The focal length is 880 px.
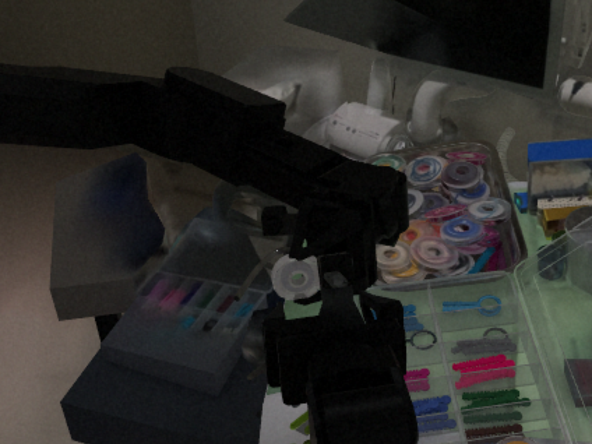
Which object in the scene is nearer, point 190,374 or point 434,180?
point 434,180

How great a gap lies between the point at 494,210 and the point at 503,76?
0.46m

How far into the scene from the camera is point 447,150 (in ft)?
4.12

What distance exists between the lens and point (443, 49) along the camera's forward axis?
151.8cm

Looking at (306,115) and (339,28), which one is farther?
(306,115)

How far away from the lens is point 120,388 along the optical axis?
1.63m

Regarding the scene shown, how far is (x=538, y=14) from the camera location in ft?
4.40

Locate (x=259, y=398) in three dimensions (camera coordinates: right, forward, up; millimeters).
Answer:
(-66, 1585, -315)

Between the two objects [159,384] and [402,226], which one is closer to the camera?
[402,226]

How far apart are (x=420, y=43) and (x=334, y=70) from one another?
359mm

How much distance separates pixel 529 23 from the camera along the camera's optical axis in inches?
53.65

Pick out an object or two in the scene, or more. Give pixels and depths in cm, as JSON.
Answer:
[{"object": "clear spool", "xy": [299, 292], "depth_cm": 85.7}, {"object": "blue topped box", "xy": [582, 166], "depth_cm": 108.5}, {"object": "elastic spool", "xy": [444, 256], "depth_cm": 107.6}]

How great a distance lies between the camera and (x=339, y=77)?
183.1 cm

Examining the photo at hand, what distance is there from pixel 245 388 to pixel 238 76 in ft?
2.14

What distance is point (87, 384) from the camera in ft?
5.38

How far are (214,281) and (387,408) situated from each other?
3.899 ft

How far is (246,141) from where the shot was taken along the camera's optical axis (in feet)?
3.45

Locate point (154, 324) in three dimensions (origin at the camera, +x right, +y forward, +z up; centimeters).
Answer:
(-27.3, 169.9, -19.7)
